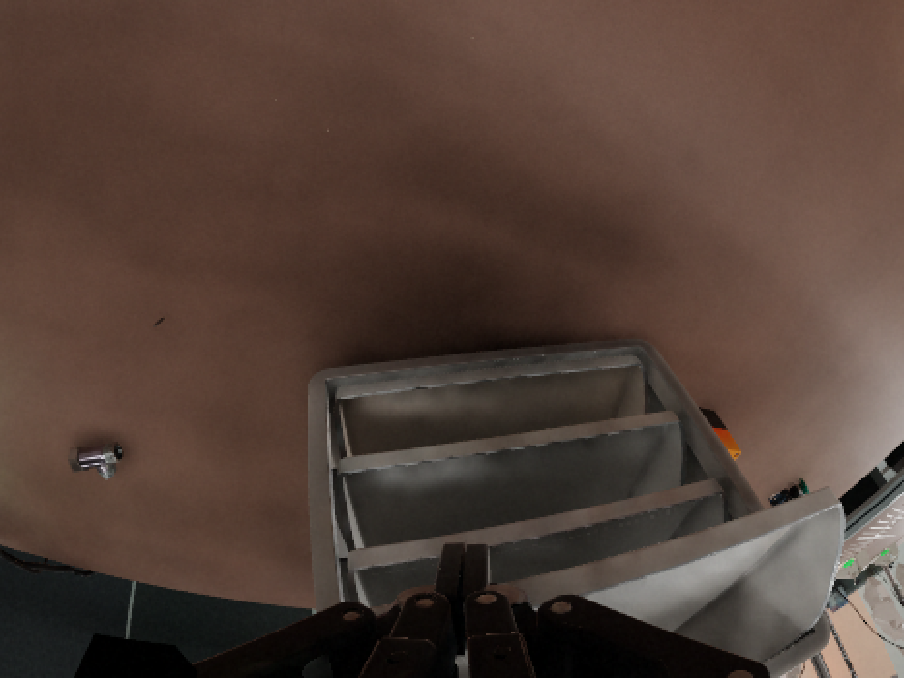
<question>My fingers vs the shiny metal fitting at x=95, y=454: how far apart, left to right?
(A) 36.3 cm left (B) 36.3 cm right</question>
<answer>(A)</answer>
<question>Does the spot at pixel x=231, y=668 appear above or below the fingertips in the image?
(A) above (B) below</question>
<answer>(B)</answer>
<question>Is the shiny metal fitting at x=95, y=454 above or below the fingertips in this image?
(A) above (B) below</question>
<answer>(A)</answer>
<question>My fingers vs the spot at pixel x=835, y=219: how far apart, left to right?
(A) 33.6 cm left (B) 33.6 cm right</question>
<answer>(B)</answer>
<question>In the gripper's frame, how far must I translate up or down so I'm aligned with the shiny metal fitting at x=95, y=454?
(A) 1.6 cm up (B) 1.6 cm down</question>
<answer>(B)</answer>
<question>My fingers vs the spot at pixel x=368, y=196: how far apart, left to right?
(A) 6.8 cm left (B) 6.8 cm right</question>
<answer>(A)</answer>
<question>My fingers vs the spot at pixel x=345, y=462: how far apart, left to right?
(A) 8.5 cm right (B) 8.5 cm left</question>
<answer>(B)</answer>
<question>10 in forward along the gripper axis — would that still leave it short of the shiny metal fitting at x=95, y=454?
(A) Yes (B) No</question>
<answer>(B)</answer>
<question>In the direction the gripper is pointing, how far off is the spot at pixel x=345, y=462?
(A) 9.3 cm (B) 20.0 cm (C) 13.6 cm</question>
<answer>(C)</answer>
